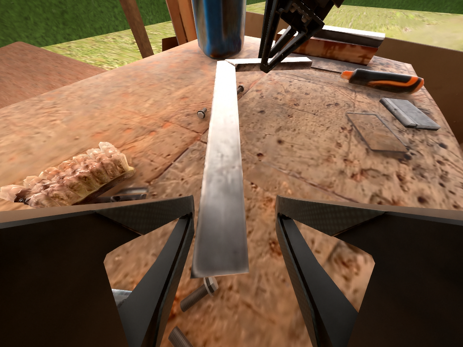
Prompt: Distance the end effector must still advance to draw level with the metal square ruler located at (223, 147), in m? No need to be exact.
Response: 0.04 m

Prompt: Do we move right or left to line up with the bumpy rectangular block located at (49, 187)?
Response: left

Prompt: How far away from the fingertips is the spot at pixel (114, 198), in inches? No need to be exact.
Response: 5 in

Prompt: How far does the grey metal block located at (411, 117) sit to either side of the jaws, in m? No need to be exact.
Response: right by 0.30 m

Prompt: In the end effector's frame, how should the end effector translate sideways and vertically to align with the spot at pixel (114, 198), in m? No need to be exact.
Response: left by 0.12 m / down by 0.02 m

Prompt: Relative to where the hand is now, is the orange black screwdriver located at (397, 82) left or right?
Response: right

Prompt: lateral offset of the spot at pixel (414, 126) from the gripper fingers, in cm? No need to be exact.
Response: right by 29 cm

